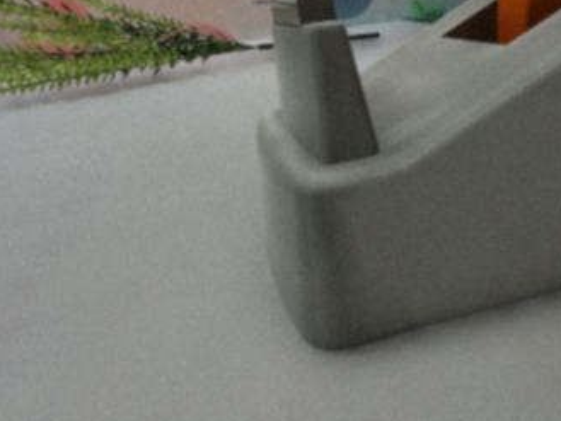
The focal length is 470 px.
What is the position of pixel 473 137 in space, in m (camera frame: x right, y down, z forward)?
(0.025, -0.010, 0.058)

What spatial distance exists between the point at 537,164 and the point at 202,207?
0.282 feet

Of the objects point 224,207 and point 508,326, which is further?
point 224,207

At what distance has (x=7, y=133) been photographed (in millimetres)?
265

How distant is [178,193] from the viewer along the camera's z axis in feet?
0.455

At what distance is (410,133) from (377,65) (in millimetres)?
39

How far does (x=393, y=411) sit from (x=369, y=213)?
0.079 ft

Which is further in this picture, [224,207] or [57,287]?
[224,207]

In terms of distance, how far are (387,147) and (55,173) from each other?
148 millimetres

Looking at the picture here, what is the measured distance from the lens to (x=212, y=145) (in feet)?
0.586

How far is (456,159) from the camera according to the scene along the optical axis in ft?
0.192

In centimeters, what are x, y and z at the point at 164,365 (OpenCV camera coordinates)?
(-1.6, 2.2, 7.3)

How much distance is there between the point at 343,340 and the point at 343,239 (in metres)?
0.015

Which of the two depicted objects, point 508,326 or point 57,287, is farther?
point 57,287

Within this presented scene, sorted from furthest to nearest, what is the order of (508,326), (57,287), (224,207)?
1. (224,207)
2. (57,287)
3. (508,326)

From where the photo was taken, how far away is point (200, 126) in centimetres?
21.0

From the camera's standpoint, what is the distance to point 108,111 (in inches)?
11.04

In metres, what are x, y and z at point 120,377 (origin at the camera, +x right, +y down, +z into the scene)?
(-0.021, 0.023, 0.073)

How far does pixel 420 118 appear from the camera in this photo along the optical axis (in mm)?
64

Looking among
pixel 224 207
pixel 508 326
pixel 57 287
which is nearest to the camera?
pixel 508 326

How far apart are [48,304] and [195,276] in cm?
2.6

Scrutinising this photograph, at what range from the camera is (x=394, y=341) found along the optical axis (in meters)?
0.065

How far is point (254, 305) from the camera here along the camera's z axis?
81 millimetres
